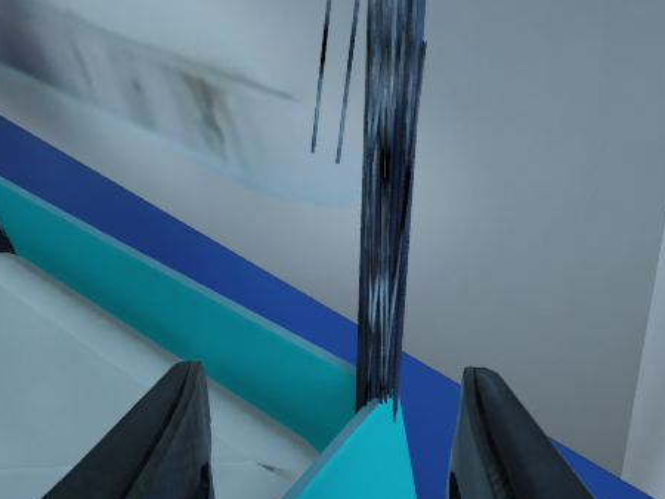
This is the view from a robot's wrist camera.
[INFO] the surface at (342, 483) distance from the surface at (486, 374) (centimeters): 9.1
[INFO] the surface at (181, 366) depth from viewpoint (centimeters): 9.8
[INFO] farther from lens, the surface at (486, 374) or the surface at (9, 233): surface at (9, 233)
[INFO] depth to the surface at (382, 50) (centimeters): 12.7
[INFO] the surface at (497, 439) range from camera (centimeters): 8.2
